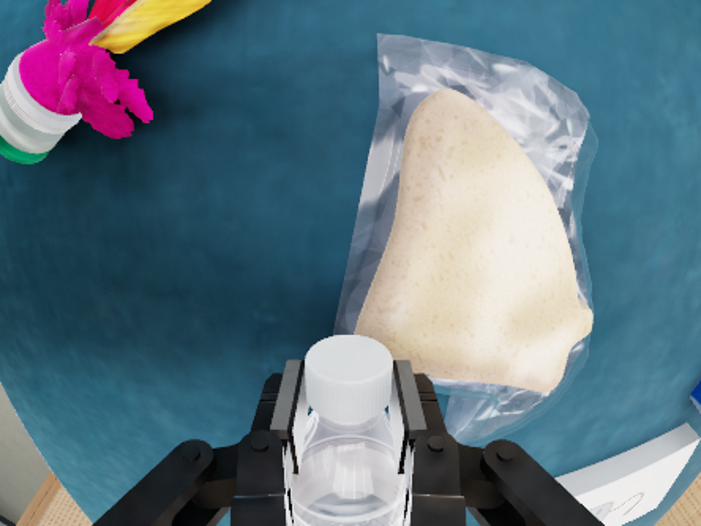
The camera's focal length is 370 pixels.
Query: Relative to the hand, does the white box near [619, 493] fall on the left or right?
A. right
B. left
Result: A
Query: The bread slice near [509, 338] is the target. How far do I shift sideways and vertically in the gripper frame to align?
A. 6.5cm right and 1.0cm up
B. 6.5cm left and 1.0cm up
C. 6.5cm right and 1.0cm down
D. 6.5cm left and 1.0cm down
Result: A
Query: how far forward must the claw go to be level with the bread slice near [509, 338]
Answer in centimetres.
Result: 1.5cm
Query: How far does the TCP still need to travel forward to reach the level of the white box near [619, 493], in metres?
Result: 0.010m
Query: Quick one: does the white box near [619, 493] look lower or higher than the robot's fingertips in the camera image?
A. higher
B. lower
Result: B
